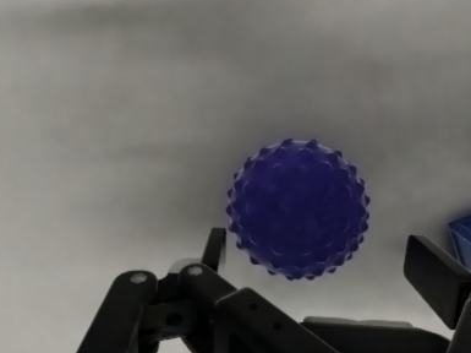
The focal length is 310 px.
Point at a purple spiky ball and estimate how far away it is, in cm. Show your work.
Position in the image: (285, 212)
Endpoints: (232, 232), (364, 186)
Apparent size = √((364 − 232)² + (232 − 186)²) = 140 px
Physical size ≈ 7.7 cm
Distance from the camera = focal length × physical size ÷ apparent size = 310 × 7.7 ÷ 140 = 17.1 cm
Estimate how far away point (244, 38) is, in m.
0.211
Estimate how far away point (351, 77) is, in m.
0.214
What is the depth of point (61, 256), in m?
0.268
